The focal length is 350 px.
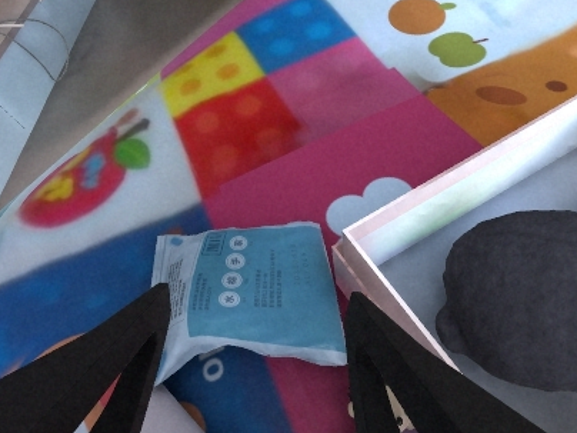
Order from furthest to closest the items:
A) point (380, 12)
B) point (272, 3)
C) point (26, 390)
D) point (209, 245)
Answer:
point (272, 3)
point (380, 12)
point (209, 245)
point (26, 390)

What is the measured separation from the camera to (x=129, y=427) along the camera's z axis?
3.31 inches

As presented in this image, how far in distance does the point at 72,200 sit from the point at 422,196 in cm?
28.1

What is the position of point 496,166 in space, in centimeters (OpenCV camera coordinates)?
(11.5, -2.8, 19.9)

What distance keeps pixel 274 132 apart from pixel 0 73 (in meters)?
1.414

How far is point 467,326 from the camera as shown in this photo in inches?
6.28

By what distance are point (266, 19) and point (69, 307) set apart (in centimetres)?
33.7

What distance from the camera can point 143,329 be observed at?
86mm

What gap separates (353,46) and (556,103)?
0.565 feet

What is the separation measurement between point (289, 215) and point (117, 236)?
138mm

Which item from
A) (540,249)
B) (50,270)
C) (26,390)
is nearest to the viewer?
(26,390)

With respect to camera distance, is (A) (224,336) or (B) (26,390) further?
(A) (224,336)

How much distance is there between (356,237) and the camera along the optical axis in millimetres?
176

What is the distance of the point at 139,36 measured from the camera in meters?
1.517

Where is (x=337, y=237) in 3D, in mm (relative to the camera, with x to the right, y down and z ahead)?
(33, 15, 241)

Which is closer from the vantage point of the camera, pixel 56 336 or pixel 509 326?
pixel 509 326

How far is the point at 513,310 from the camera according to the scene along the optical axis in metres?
0.142

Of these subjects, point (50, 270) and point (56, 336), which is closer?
point (56, 336)

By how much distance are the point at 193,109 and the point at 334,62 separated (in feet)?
0.462

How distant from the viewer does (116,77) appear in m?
1.369

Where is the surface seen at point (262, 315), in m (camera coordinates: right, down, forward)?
(-0.014, 0.052, 0.180)

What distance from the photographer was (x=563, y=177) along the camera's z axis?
0.235 m

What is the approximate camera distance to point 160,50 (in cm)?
141.6
